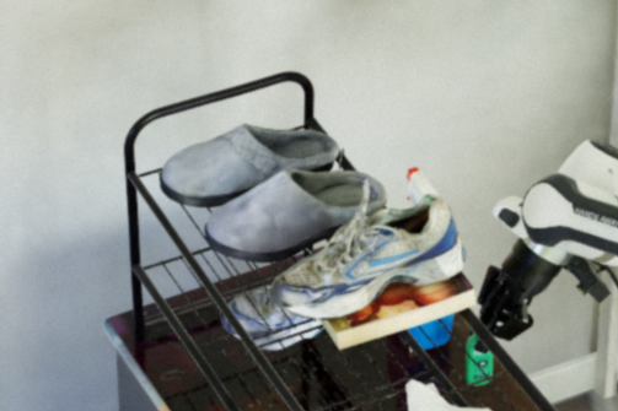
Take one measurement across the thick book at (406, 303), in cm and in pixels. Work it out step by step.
Actual size: about 20.8 cm
Opposite edges: (326, 330), (470, 282)
Size in pixels = sqrt((470 - 326)^2 + (330 - 282)^2) = 152 px
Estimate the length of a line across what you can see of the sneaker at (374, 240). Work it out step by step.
Actual size: about 24.4 cm
Opposite edges: (277, 276), (452, 213)
Size in pixels = sqrt((452 - 277)^2 + (276 - 213)^2) = 186 px
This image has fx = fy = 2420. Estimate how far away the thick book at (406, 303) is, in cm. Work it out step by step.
Distance from the camera = focal length * actual size / size in pixels = 2420 * 20.8 / 152 = 331.2 cm
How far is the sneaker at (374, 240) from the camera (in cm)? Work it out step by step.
Distance from the camera = focal length * actual size / size in pixels = 2420 * 24.4 / 186 = 317.5 cm
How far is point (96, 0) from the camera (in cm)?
361.6
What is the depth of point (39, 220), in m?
3.823
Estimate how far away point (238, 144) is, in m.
3.359
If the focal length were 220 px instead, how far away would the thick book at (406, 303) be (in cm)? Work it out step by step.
Distance from the camera = focal length * actual size / size in pixels = 220 * 20.8 / 152 = 30.1 cm
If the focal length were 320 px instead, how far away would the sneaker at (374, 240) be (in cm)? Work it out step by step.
Distance from the camera = focal length * actual size / size in pixels = 320 * 24.4 / 186 = 42.0 cm
